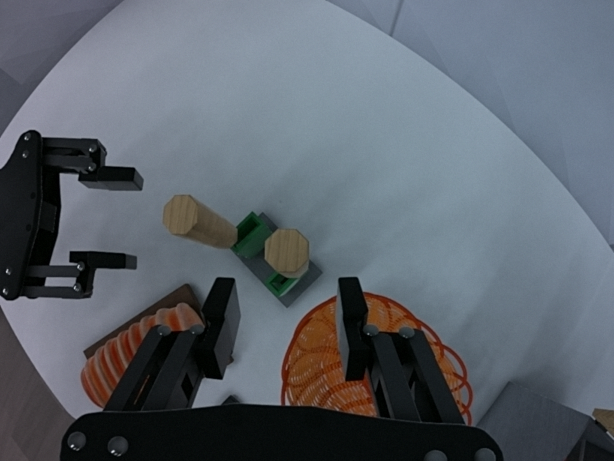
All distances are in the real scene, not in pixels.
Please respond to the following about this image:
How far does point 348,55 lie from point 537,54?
0.661 ft

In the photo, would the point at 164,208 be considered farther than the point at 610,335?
No

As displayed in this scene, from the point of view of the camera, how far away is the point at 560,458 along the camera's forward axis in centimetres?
12.7

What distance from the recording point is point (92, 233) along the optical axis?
28.0cm

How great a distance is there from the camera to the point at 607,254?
0.27 metres

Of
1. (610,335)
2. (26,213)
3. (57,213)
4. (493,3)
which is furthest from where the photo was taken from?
(610,335)

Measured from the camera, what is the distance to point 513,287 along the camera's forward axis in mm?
266

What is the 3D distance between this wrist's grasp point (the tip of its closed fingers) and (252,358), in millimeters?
181

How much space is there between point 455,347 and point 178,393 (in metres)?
0.27

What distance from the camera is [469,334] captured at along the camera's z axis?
0.850 feet

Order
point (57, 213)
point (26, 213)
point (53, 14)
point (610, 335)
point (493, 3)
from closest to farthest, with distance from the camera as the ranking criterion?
point (26, 213) → point (57, 213) → point (493, 3) → point (610, 335) → point (53, 14)

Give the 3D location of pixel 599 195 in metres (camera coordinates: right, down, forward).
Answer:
(0.337, -0.040, 0.246)

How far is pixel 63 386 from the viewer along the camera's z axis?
0.25m

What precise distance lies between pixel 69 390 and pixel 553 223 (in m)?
0.58

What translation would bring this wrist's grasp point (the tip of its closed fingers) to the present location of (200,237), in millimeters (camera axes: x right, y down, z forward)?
(-41, -22, 28)

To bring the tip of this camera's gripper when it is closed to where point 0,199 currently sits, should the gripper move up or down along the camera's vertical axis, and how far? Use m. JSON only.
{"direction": "up", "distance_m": 0.041}

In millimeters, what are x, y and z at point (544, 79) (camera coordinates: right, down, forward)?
(226, -143, 210)

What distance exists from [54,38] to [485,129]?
2.144ft

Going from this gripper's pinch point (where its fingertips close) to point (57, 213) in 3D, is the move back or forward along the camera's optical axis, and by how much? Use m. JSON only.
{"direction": "forward", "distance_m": 0.025}

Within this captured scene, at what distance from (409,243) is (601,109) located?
9.22 inches

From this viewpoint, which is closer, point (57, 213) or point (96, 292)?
point (57, 213)

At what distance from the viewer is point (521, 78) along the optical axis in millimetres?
233

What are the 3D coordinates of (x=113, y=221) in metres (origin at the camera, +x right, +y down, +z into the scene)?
(-0.201, -0.009, 0.281)

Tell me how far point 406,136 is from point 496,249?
0.15m

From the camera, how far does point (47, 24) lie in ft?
0.96

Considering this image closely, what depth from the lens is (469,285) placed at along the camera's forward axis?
26.7 centimetres

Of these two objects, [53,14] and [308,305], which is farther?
[53,14]
